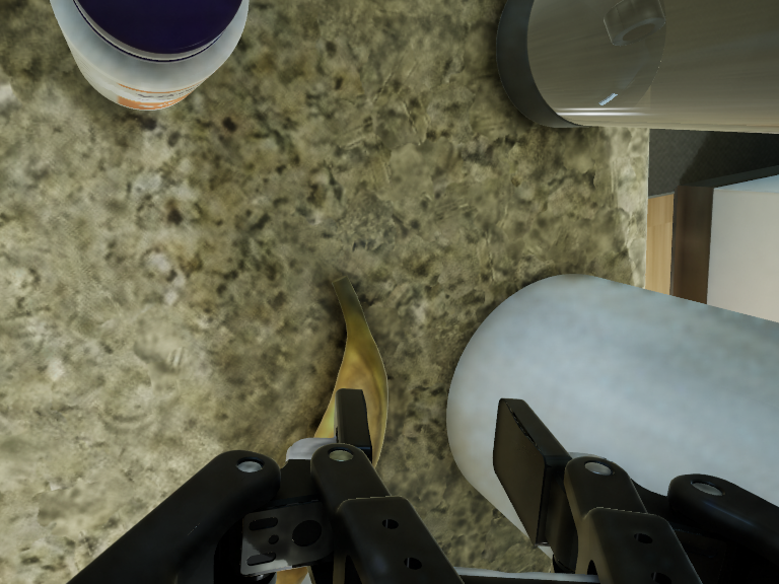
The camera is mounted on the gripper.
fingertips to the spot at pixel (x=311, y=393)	4.5 in
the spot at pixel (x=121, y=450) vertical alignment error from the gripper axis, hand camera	down 1.9 in
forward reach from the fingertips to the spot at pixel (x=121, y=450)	2.9 in
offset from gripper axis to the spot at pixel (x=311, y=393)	left 1.4 in; down 1.3 in
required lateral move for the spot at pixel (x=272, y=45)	left
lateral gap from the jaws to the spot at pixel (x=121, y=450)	left 4.7 in
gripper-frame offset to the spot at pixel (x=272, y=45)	left 2.0 in; up 4.8 in; forward 3.7 in
